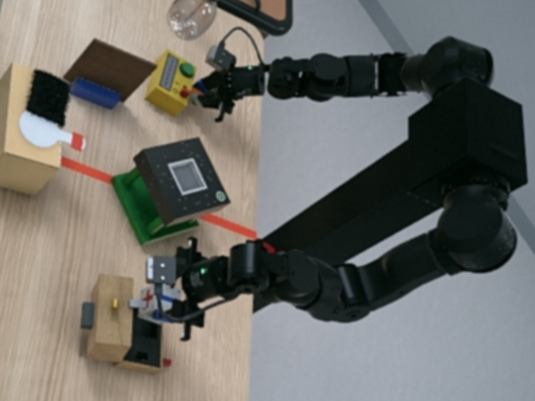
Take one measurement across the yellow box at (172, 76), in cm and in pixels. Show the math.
Actual size ≈ 11.3 cm
Edge pixels: (162, 110), (179, 56)
Apparent size = √((179 − 162)² + (110 − 56)²) = 57 px
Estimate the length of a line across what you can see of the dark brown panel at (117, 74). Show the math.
Actual size ≈ 12.5 cm
Edge pixels: (78, 58), (141, 84)
Apparent size = √((141 − 78)² + (84 − 58)²) = 68 px
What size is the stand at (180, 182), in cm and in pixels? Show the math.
Actual size ≈ 17.2 cm
Edge pixels: (124, 209), (214, 167)
Apparent size = √((214 − 124)² + (209 − 167)²) = 99 px
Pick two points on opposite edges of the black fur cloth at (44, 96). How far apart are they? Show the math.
Actual size ≈ 6.7 cm
Edge pixels: (27, 92), (68, 103)
Apparent size = √((68 − 27)² + (103 − 92)²) = 42 px
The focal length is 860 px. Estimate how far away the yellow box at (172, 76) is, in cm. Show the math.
Distance from the camera = focal length × actual size / apparent size = 860 × 11.3 / 57 = 170.5 cm
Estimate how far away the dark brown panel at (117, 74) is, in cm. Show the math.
Distance from the camera = focal length × actual size / apparent size = 860 × 12.5 / 68 = 158.1 cm
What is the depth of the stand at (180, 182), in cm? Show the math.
Distance from the camera = focal length × actual size / apparent size = 860 × 17.2 / 99 = 149.4 cm
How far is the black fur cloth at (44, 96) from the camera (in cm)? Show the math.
Distance from the camera = focal length × actual size / apparent size = 860 × 6.7 / 42 = 137.2 cm
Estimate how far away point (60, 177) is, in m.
1.448
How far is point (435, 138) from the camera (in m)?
1.320
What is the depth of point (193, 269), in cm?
125.8
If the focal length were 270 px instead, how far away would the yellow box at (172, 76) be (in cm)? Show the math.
Distance from the camera = focal length × actual size / apparent size = 270 × 11.3 / 57 = 53.5 cm
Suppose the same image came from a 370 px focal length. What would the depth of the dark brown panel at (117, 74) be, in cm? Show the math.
Distance from the camera = focal length × actual size / apparent size = 370 × 12.5 / 68 = 68.0 cm
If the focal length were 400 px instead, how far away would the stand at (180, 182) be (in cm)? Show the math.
Distance from the camera = focal length × actual size / apparent size = 400 × 17.2 / 99 = 69.5 cm
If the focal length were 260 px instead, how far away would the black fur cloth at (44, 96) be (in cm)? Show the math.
Distance from the camera = focal length × actual size / apparent size = 260 × 6.7 / 42 = 41.5 cm
